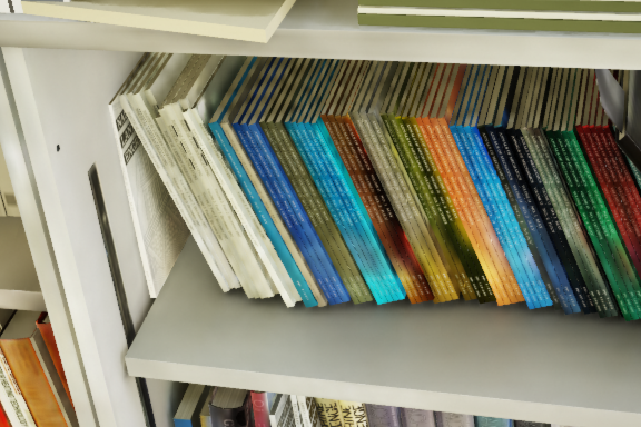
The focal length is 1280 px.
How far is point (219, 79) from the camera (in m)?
1.289
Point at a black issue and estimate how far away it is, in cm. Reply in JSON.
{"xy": [580, 285], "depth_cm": 128.0}
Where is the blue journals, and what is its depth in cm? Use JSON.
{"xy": [472, 151], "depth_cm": 121.6}
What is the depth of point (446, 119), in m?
1.209
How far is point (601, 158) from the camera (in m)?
1.187
